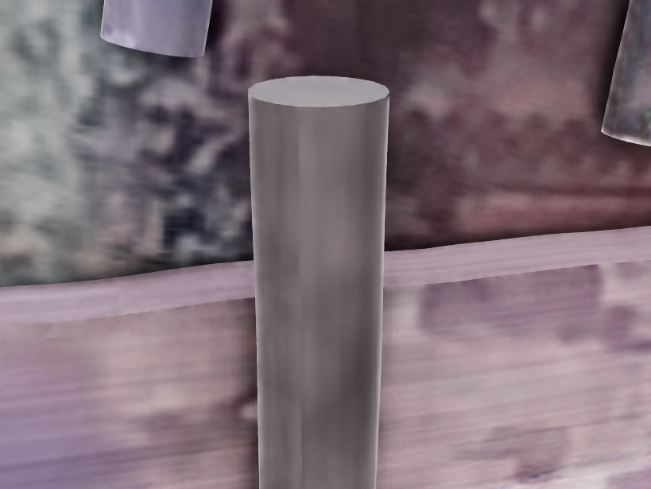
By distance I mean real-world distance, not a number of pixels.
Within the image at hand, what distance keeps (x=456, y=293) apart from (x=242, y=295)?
0.04m

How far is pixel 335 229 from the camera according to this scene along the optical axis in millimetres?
138

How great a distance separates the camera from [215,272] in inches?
7.06

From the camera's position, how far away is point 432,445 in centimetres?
18.9

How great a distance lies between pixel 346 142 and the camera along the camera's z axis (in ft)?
0.43

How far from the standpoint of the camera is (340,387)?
14.9 centimetres

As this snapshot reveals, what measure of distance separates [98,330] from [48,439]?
25 millimetres

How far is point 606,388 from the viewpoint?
19.5 cm

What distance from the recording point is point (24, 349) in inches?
6.21

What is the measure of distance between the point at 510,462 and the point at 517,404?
1.6 cm

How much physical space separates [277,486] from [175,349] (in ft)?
0.11

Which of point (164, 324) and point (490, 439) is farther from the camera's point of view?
point (490, 439)

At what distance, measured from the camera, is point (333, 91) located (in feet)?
0.46

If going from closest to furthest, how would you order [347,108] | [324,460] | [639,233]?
[347,108] → [324,460] → [639,233]

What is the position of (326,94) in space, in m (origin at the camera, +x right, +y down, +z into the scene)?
(0.000, -0.024, 0.137)

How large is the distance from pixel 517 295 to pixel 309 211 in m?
0.06

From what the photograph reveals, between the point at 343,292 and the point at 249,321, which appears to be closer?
the point at 343,292

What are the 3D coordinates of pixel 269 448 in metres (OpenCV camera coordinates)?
(-0.010, 0.038, 0.158)

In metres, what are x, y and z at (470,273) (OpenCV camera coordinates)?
(0.031, 0.006, 0.181)

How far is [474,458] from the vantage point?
7.61 inches

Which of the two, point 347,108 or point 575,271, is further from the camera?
point 575,271

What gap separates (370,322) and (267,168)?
0.108ft

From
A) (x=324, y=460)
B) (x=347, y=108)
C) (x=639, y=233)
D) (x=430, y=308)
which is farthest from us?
(x=639, y=233)
